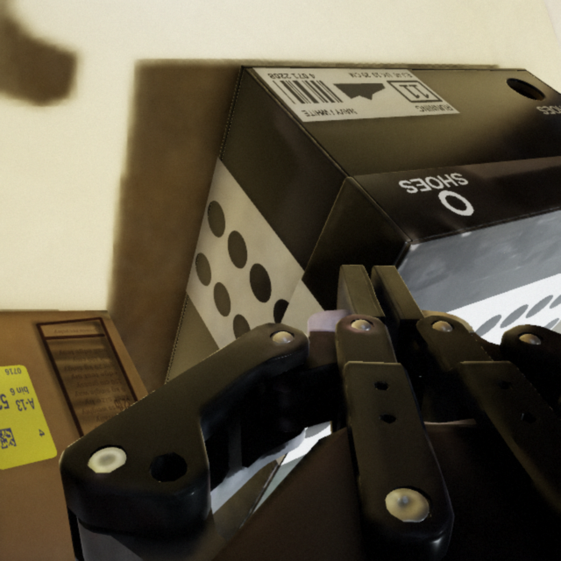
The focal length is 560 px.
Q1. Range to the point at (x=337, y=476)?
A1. 8.7 centimeters

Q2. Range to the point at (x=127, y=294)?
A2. 32.7 centimeters

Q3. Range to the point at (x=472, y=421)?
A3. 10.1 centimeters

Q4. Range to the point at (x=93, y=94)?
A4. 22.6 centimeters

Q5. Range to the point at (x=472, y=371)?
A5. 10.2 centimeters

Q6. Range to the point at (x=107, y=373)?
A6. 29.1 centimeters

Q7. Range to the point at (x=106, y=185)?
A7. 26.3 centimeters

